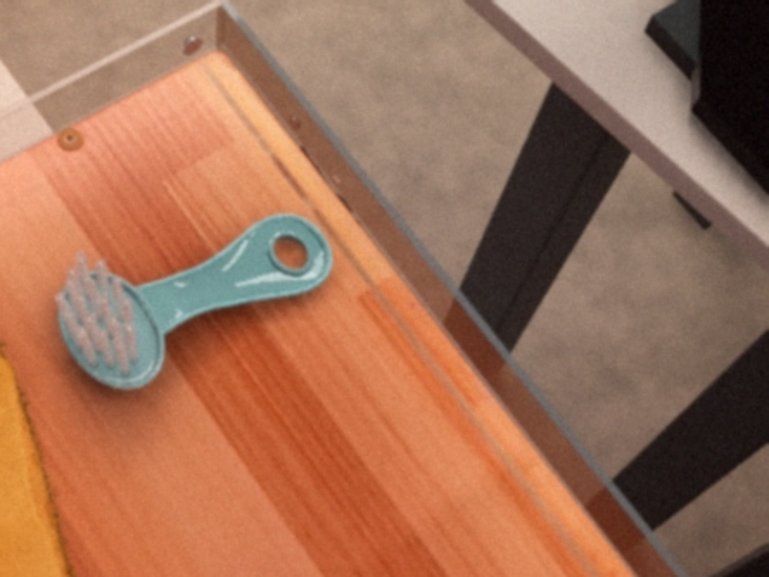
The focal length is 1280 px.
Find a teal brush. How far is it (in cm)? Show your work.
Position in the image: (111, 348)
Edges: (60, 329), (326, 279)
Span in the image = √((326 − 60)² + (329 − 279)²) = 271 px
Actual span ≈ 9.1 cm
Distance from the camera = focal length × actual span ÷ span in the image = 1280 × 9.1 ÷ 271 = 43.0 cm
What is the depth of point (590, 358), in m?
0.944
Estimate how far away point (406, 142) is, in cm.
100.3
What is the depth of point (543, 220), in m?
0.690
